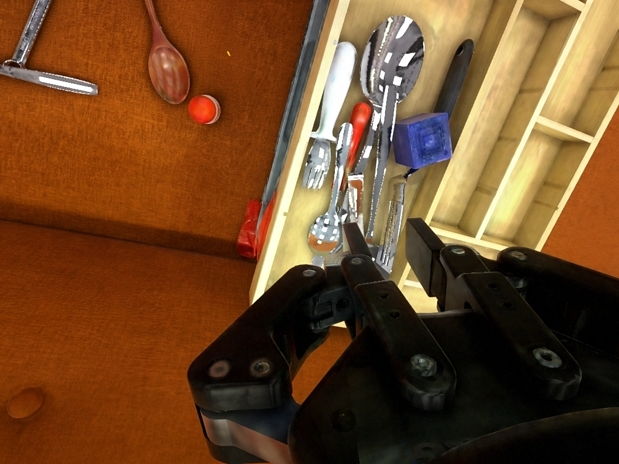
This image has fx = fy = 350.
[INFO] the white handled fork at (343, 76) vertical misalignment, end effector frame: 7.9 cm up
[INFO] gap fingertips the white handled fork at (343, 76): 19.9 cm
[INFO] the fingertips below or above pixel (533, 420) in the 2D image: above
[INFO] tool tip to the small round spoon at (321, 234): 18.8 cm
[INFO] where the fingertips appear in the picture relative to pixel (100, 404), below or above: above
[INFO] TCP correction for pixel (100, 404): 20.3 cm to the left, 16.8 cm down
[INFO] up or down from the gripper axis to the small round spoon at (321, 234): down
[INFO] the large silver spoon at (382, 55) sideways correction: 3.7 cm to the right
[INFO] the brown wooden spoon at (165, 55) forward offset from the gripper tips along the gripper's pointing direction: 27.9 cm
